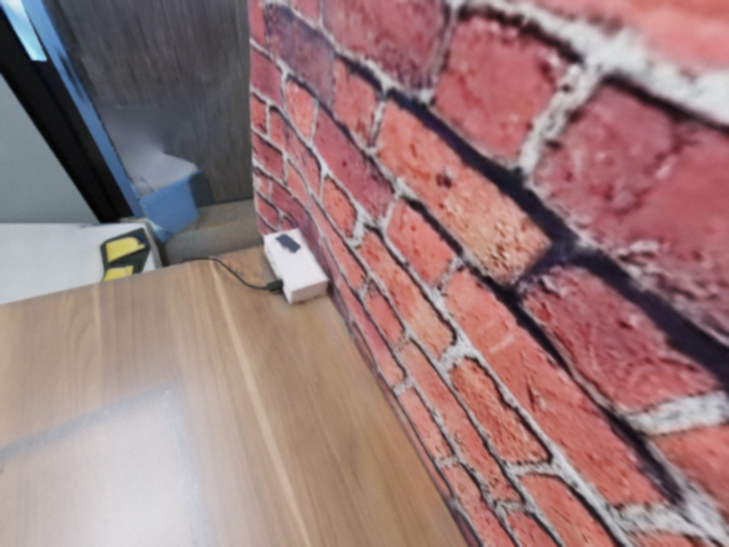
The photo places the surface at (305,386) at a depth of 0.437 m.
Seen from the camera, the blue bin at (183,209) lies at a depth of 1.574 m.
Looking through the camera, the surface at (358,490) is about 0.373 m away.
Between the white power strip at (300,275) and the surface at (243,236), the more distant from the lens is the surface at (243,236).
The estimated depth of the surface at (450,245) from the camera is 0.250 m.
The scene depth at the surface at (96,32) is 1.050 m.
In this image, the depth of the surface at (148,238) is roughly 1.334 m.
